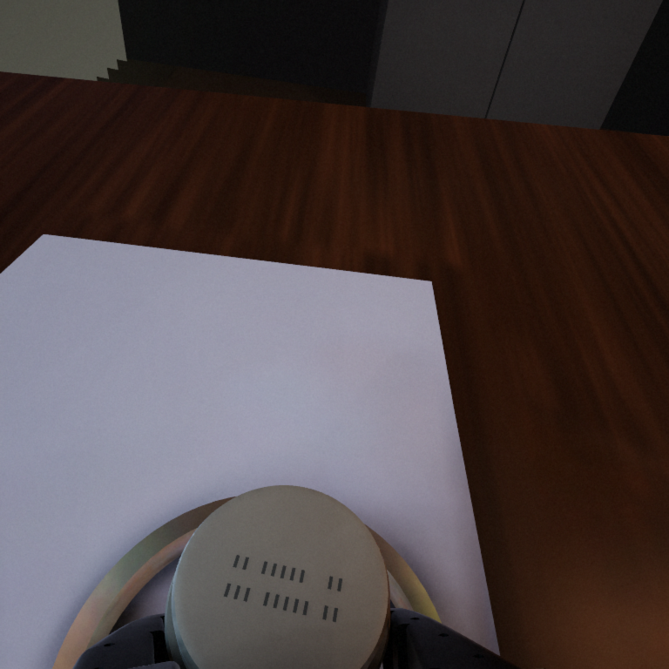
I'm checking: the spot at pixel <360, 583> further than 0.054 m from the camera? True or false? true
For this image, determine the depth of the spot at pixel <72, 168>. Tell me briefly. Estimated at 0.282 m.
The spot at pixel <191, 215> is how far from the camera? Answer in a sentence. The depth is 0.264 m.
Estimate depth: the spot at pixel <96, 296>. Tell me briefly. Roughly 0.212 m from the viewpoint.
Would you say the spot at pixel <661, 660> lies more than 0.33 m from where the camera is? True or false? false
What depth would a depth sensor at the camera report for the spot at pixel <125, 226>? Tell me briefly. 0.251 m from the camera.
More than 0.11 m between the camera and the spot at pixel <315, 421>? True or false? true
